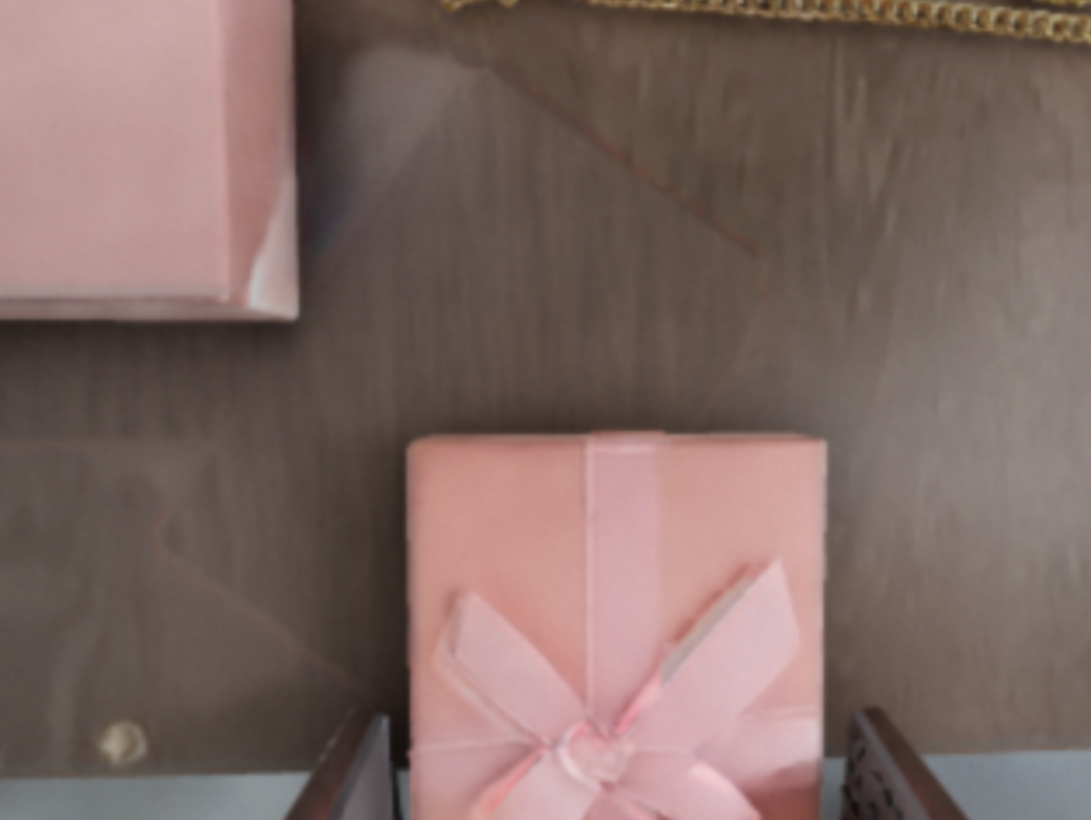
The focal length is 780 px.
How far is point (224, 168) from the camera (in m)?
0.122
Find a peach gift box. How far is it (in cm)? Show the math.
Position in the image: (543, 613)
Endpoints: (409, 696), (823, 696)
Size in the image = 823 - 409 = 414 px
Real size ≈ 7.0 cm
Depth = focal length · real size / size in the image = 780 · 7.0 / 414 = 13.2 cm
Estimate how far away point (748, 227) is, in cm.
15.3
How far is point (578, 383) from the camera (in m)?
0.155
